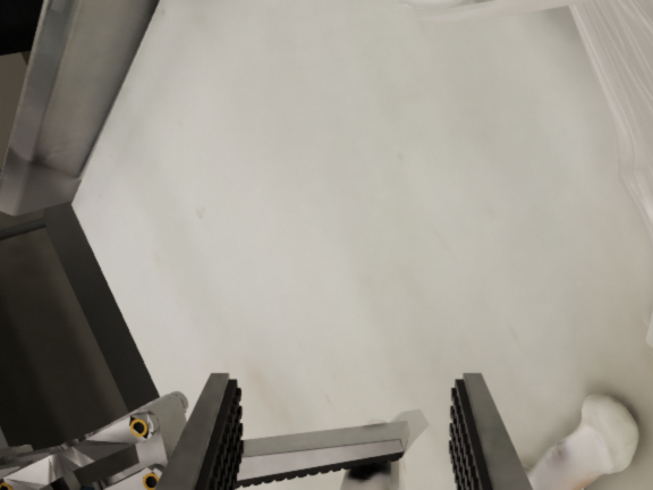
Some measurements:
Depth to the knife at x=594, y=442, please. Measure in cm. 44.6 cm
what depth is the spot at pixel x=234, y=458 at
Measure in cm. 18.0 cm
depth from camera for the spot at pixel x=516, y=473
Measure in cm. 15.2 cm
